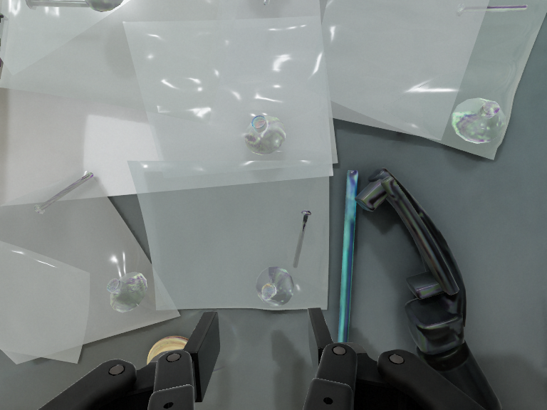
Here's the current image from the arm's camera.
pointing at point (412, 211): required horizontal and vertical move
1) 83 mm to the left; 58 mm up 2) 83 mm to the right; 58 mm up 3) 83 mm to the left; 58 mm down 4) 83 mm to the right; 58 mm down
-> 2
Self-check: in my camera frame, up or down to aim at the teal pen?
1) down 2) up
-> 2
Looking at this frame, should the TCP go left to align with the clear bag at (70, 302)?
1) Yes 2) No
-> 1
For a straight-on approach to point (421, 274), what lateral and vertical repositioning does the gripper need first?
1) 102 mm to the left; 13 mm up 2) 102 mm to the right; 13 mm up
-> 2
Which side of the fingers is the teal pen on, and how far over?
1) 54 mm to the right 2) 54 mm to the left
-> 1
